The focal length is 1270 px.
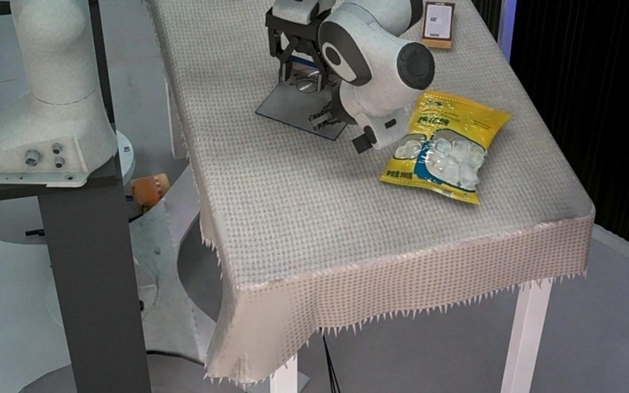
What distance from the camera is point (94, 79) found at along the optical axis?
77.78 inches

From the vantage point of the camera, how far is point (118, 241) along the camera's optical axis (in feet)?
7.126

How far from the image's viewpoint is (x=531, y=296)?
86.36 inches

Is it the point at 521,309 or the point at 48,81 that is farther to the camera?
the point at 521,309

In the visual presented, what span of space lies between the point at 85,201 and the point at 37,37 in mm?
387

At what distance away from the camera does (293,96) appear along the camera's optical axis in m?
2.214

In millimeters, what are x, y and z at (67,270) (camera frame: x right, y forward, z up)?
(-427, 2198, -128)

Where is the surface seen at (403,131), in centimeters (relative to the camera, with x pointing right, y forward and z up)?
(13.9, 199.2, 10.3)

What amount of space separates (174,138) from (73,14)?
1333 millimetres

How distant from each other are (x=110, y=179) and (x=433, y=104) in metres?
0.562

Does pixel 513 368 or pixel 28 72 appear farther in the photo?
pixel 513 368

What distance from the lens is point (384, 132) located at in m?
1.973

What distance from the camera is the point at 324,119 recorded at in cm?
204.9

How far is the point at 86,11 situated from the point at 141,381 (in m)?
0.889

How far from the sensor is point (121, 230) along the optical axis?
215.6 cm

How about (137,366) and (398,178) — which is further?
(137,366)

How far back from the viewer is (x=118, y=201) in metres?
2.108
